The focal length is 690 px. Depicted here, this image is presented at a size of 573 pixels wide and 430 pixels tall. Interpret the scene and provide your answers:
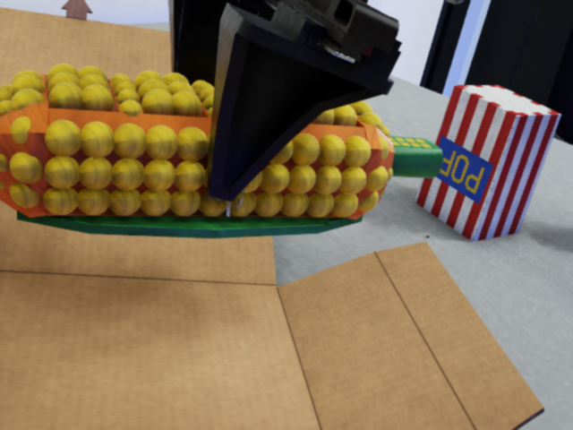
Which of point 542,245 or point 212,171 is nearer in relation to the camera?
point 212,171

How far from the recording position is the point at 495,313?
432 millimetres

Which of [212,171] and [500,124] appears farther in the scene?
[500,124]

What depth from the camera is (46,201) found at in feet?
0.872

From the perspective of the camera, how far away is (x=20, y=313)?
34.0cm

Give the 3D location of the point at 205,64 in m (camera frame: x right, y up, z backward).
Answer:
(-0.039, 0.073, -0.333)

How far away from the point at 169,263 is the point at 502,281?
228mm

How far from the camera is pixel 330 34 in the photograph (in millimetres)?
221

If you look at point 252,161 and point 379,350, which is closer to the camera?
point 252,161

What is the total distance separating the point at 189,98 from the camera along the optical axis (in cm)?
28.0

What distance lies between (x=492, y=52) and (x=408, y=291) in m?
1.718

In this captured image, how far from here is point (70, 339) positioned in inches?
13.00

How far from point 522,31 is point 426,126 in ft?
4.735

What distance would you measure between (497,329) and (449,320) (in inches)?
3.53

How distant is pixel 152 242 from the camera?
0.401m

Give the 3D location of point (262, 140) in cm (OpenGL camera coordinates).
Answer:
(-0.9, 2.9, -27.0)

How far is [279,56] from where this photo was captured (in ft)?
0.819

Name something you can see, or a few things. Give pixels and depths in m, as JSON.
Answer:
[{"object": "striped container", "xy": [475, 204], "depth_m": 0.509}]
